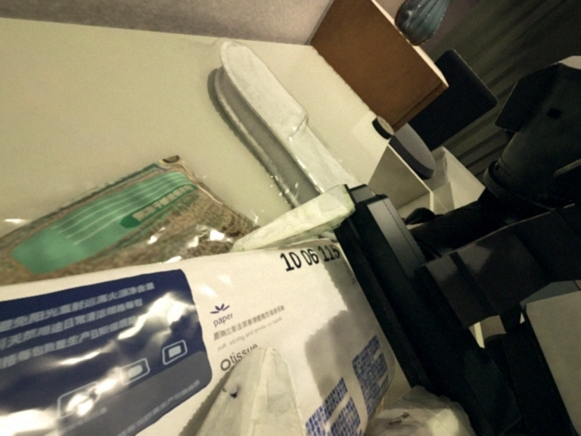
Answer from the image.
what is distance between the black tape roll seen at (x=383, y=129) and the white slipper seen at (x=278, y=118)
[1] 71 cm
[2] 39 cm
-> [2] 39 cm
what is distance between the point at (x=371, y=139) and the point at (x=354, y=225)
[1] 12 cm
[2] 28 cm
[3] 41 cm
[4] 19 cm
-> [3] 41 cm
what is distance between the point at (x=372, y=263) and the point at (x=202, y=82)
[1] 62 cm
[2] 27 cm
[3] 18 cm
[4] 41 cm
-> [2] 27 cm
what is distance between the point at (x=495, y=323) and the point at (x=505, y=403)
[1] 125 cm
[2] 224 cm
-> [1] 125 cm
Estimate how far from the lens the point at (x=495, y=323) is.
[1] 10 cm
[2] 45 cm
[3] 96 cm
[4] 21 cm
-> [3] 96 cm
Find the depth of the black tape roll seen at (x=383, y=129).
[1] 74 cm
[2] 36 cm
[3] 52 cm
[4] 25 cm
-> [3] 52 cm
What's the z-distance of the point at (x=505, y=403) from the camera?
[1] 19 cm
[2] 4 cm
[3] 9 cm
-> [3] 9 cm
